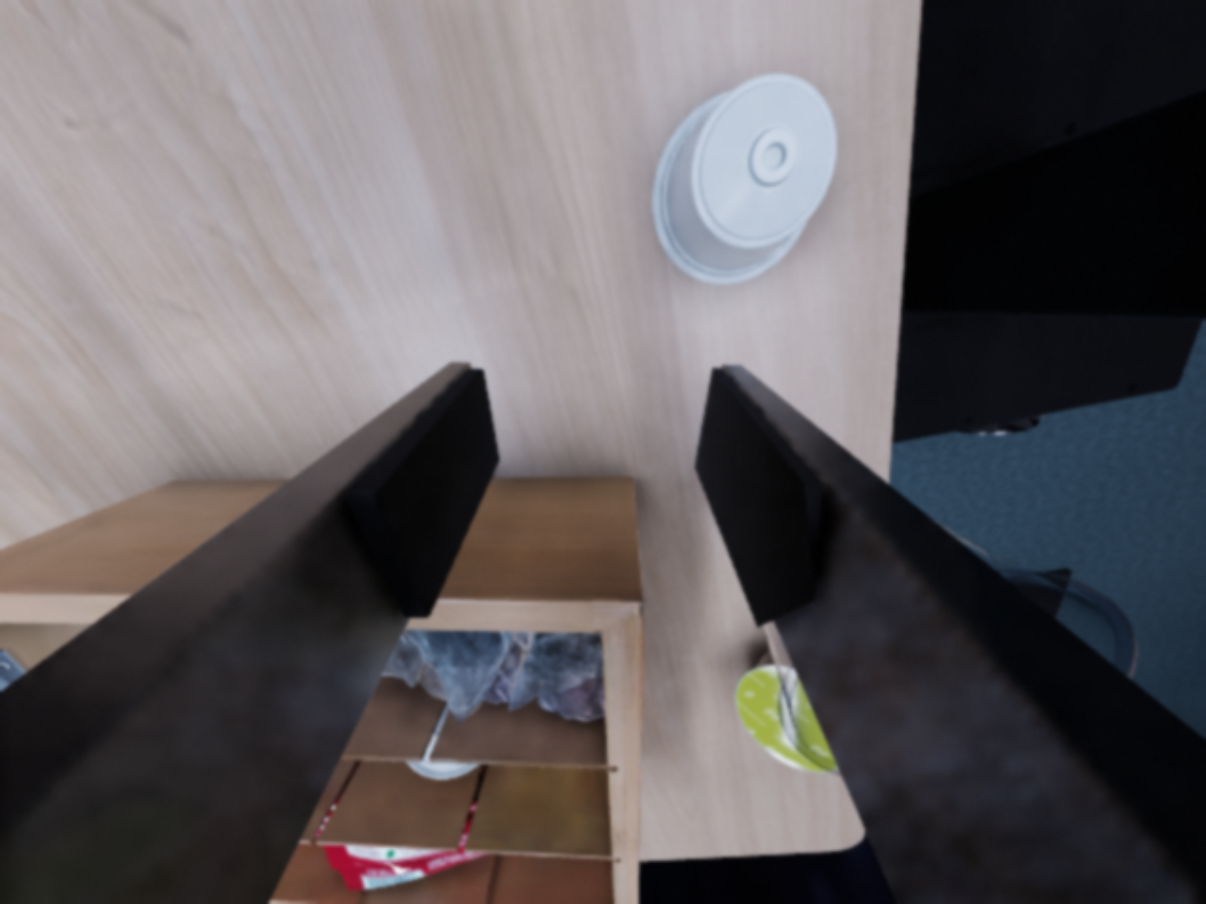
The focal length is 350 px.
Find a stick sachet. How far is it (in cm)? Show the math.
Location: (377, 872)
Edges: (344, 880), (465, 861)
Size in pixels = √((465 - 344)² + (880 - 861)²) = 122 px
True size ≈ 6.4 cm
Depth = focal length × true size / size in pixels = 350 × 6.4 / 122 = 18.4 cm
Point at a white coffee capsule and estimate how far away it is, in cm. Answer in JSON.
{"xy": [779, 145], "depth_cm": 8.7}
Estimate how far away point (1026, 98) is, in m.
0.402
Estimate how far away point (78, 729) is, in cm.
1.9
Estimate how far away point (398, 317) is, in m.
0.140
